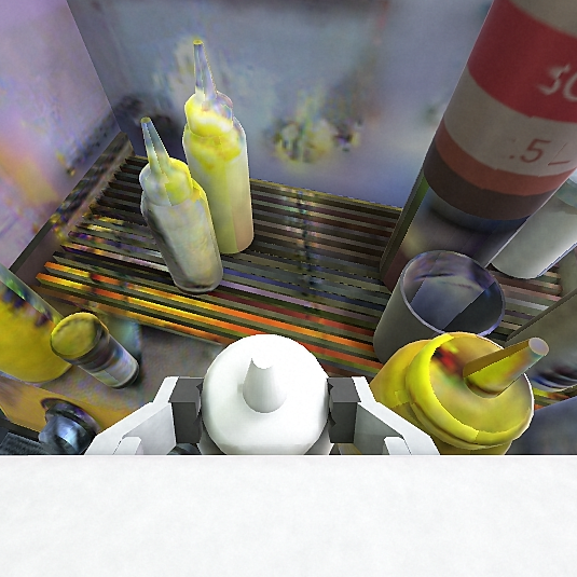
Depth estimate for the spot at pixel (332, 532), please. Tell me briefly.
Roughly 0.069 meters from the viewpoint.

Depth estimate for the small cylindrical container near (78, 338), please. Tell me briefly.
Roughly 0.243 meters from the viewpoint.

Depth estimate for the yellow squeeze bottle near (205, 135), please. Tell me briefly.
Roughly 0.264 meters from the viewpoint.

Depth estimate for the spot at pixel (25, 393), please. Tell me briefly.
Roughly 0.330 meters from the viewpoint.

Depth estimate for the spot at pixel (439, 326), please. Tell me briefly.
Roughly 0.322 meters from the viewpoint.

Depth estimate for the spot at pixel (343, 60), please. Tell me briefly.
Roughly 0.440 meters from the viewpoint.

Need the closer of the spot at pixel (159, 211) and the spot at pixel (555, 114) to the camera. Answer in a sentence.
The spot at pixel (555, 114) is the nearer one.

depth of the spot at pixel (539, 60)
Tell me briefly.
Somewhere near 0.166 meters.

